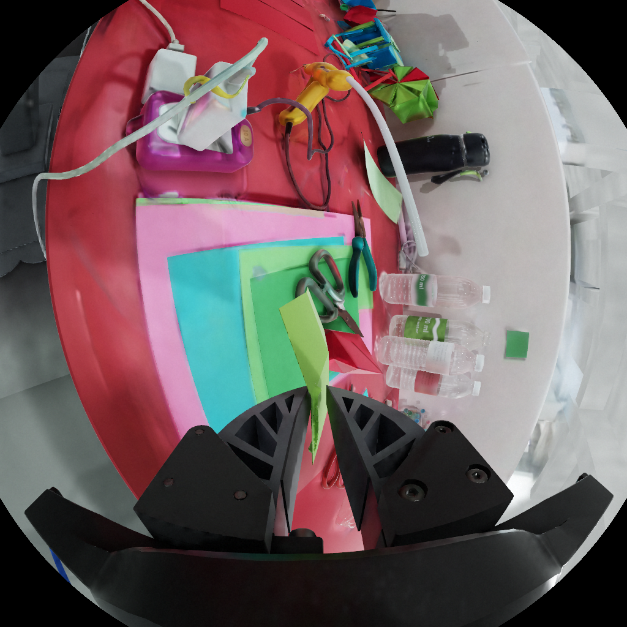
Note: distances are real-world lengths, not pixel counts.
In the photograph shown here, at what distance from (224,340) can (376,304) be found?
1.092ft

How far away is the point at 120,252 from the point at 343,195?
31.8cm

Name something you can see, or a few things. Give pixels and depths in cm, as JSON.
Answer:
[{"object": "clear plastic water bottle", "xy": [408, 286], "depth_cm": 45.4}, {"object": "black water bottle", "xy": [443, 145], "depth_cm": 35.9}, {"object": "green sheet", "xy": [296, 316], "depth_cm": 11.0}, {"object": "grey scissors", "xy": [339, 292], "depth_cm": 34.3}, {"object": "red paper sheet", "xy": [299, 34], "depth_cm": 22.8}]

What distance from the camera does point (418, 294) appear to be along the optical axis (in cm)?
44.3

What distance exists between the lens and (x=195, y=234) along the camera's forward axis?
182mm

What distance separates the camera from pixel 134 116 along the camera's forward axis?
0.12 m

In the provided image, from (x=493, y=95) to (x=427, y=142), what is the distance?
0.24 meters

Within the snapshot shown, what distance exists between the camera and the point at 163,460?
0.17 metres

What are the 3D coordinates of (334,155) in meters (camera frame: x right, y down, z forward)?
(0.031, -0.242, 0.330)

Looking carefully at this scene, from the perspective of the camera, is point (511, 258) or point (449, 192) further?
point (449, 192)

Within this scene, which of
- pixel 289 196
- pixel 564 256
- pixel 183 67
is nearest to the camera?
pixel 183 67

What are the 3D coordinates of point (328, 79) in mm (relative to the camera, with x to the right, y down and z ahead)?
(17, -262, 195)

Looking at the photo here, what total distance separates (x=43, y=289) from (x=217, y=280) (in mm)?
789

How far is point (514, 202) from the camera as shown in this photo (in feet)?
1.17

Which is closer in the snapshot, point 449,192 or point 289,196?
point 289,196

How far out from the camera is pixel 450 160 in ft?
1.21

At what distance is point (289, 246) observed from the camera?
27.0 cm

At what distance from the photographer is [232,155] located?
169 millimetres
